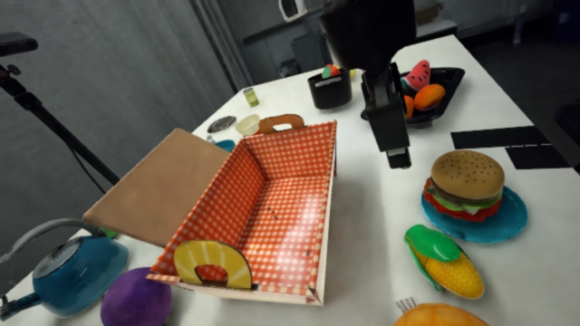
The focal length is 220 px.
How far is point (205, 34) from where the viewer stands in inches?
68.47

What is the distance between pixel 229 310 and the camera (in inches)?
10.72

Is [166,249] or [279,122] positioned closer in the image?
[166,249]

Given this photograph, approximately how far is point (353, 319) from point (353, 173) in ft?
0.727

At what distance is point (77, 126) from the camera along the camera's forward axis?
93.7 centimetres

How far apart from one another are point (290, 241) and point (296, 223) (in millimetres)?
31

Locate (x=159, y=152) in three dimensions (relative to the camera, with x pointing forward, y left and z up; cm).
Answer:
(42.8, 25.3, 2.0)

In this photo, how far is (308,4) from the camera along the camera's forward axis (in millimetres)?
183

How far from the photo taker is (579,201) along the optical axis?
23.9 centimetres

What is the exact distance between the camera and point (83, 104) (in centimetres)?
96.9

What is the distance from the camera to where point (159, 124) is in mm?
1286

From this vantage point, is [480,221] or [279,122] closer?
[480,221]

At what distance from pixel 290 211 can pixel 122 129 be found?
118.5cm

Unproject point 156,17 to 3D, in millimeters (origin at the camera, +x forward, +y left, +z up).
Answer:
(1360, 819, 891)

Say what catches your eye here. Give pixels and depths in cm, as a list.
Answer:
- red checkered basket (275, 173): 42.5 cm
- teal kettle (103, 269): 36.0 cm
- toy corn cob (464, 276): 19.0 cm
- toy burger (474, 181): 22.8 cm
- black pot (327, 89): 55.7 cm
- orange fruit (433, 98): 42.0 cm

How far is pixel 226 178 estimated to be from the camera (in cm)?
34.8

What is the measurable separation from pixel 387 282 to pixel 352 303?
44 mm

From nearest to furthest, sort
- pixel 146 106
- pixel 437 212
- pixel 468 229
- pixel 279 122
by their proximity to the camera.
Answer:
pixel 468 229
pixel 437 212
pixel 279 122
pixel 146 106
